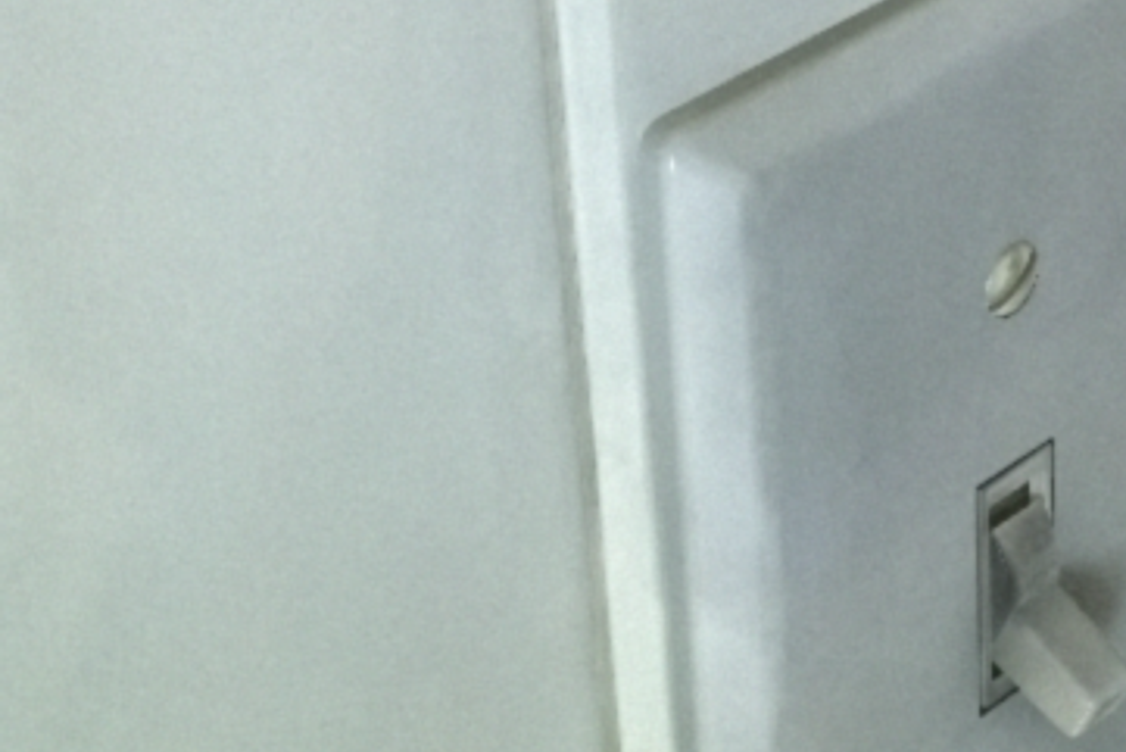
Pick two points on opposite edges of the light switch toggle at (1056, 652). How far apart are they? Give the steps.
Real size ≈ 1.9 cm
Edges: (990, 530), (1094, 723)
Size in the image = sqrt((1094 - 990)^2 + (723 - 530)^2) = 219 px
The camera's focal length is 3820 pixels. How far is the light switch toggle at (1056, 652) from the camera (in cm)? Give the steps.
Distance from the camera = focal length * real size / size in the image = 3820 * 1.9 / 219 = 33.1 cm
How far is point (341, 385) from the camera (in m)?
0.27
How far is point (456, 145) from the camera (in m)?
0.27
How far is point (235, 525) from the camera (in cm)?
26.6
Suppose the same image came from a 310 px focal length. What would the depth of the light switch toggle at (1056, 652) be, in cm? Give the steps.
Distance from the camera = focal length * real size / size in the image = 310 * 1.9 / 219 = 2.7 cm
